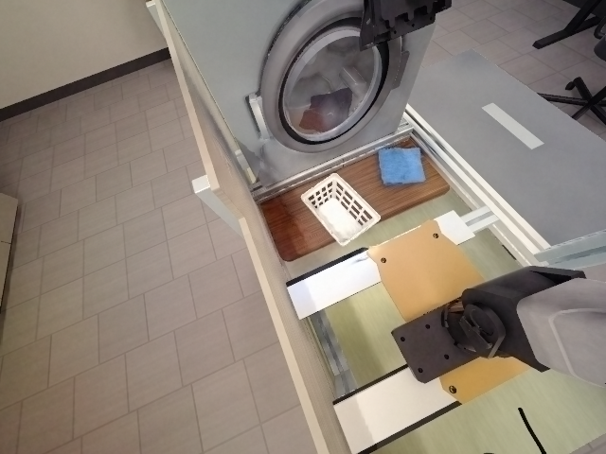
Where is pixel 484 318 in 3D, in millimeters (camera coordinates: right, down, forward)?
(173, 87, 205)

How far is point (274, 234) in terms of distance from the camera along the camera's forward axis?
511 mm

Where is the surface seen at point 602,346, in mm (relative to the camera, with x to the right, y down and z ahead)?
(185, 74, 132)

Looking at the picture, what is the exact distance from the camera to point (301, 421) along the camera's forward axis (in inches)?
41.45

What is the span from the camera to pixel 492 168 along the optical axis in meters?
0.659

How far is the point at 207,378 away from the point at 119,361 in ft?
1.833

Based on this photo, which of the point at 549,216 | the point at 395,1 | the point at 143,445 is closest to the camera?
the point at 395,1

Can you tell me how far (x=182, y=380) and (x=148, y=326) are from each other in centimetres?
39.2

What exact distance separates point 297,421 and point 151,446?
0.750m

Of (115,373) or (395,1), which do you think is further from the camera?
(115,373)

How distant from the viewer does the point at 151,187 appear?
1.737m

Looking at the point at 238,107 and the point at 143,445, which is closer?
the point at 238,107

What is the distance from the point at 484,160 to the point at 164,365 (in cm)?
177.2

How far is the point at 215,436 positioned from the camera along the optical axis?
41.97 inches

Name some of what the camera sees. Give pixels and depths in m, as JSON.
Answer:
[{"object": "white basket", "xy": [334, 217], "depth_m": 0.509}, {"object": "blue cloth", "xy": [401, 159], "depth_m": 0.545}]

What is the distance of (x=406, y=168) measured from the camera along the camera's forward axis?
53.4 cm

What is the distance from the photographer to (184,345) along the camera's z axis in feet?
4.087

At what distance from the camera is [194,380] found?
1171mm
